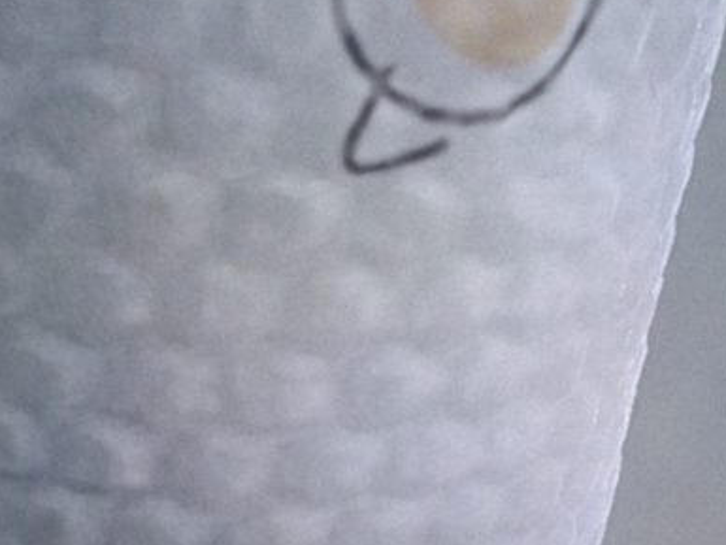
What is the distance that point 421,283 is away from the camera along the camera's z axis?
5.1 cm

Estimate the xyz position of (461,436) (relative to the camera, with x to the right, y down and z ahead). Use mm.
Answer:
(6, 11, 56)

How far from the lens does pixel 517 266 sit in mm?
54

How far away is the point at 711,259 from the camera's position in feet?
0.93

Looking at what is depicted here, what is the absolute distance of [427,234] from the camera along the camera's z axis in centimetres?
5.0

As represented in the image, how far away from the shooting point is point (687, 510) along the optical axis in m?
0.31

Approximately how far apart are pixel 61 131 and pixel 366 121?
0.02m

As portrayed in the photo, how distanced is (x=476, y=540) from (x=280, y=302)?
0.95 inches

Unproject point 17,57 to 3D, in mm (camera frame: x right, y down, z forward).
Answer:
(-19, -12, 44)

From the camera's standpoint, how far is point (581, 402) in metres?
0.06

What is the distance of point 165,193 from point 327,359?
1.4 cm

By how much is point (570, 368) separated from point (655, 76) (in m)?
0.02

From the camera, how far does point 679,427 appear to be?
0.30m

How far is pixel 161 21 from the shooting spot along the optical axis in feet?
0.14

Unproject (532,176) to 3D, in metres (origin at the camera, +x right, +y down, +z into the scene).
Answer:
(0.010, -0.006, 0.052)

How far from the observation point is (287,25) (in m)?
0.04
